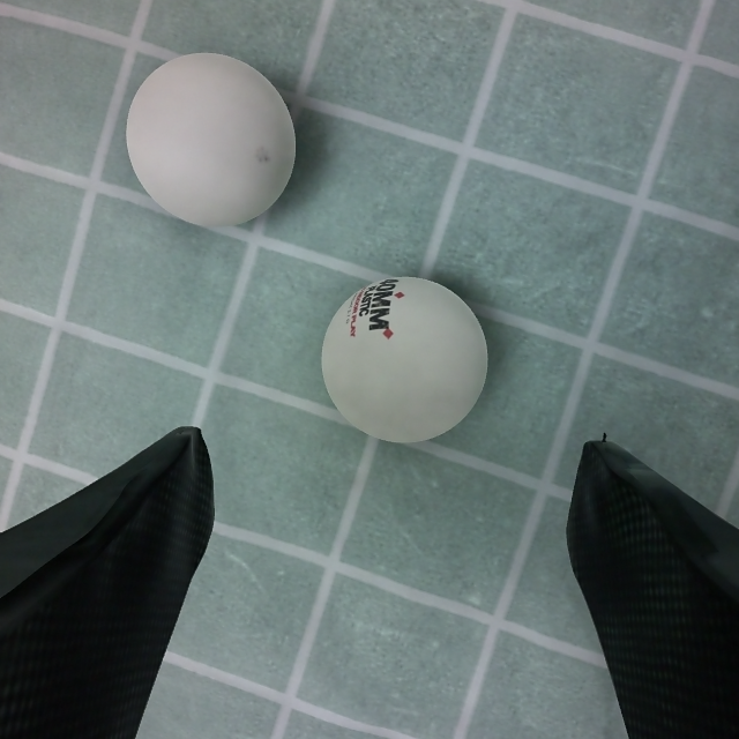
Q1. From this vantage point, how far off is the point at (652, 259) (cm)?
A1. 17.5

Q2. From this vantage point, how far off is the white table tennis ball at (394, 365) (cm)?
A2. 14.1

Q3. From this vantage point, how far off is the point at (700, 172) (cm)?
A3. 17.4

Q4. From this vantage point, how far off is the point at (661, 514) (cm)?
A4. 8.8

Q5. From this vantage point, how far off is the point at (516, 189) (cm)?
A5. 17.7

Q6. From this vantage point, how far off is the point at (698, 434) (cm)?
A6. 17.6

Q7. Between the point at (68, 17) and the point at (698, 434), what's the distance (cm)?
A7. 20.5

